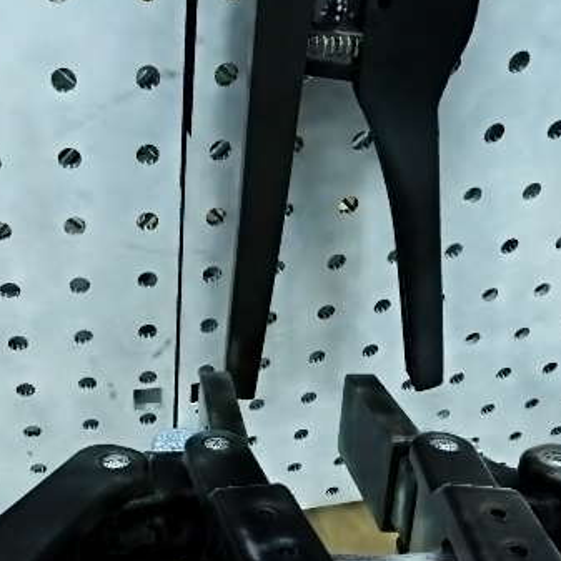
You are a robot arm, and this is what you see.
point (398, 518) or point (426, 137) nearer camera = point (398, 518)
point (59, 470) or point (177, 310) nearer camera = point (59, 470)
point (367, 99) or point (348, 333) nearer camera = point (367, 99)
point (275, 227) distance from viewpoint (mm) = 223
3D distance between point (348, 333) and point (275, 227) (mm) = 103
